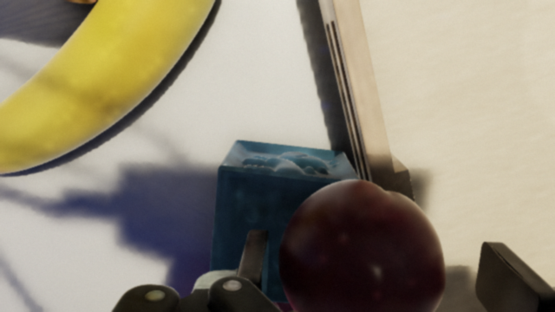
How far away does the surface at [69, 221] sit from the point where this was shot? Use a full sentence.
The surface at [69, 221] is at a depth of 22.5 cm.
how much further back is the surface at [160, 39] compared to the surface at [510, 269]
Use a full sentence.
Compared with the surface at [510, 269], the surface at [160, 39] is farther from the lens by 3.8 cm.
How far would I have to move to get from the surface at [219, 268] to the surface at [69, 221] in a straight line? Use a full sentence.
The surface at [219, 268] and the surface at [69, 221] are 10.0 cm apart.
Is the surface at [76, 301] less than 60 cm out from the lens?
yep
